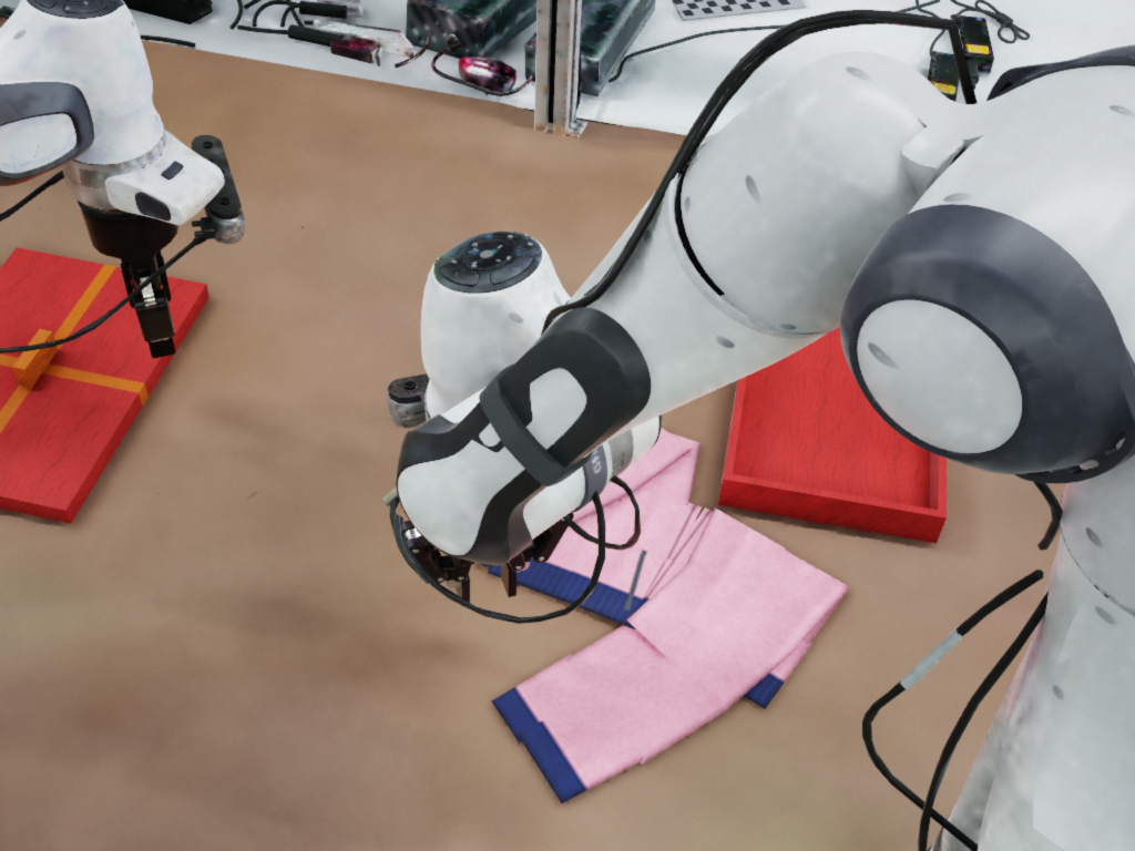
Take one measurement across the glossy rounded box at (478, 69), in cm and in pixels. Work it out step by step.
Actual size ≈ 8.0 cm
Edges: (458, 62), (517, 82)
Size in the image = sqrt((517 - 458)^2 + (82 - 62)^2) = 62 px
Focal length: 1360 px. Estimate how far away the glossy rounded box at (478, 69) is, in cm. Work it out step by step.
Depth = focal length * actual size / size in the image = 1360 * 8.0 / 62 = 175.5 cm
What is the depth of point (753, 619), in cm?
120.8
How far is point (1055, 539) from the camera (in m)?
1.30
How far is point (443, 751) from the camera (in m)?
1.11
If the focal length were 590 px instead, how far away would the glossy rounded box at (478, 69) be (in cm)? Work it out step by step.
Depth = focal length * actual size / size in the image = 590 * 8.0 / 62 = 76.1 cm
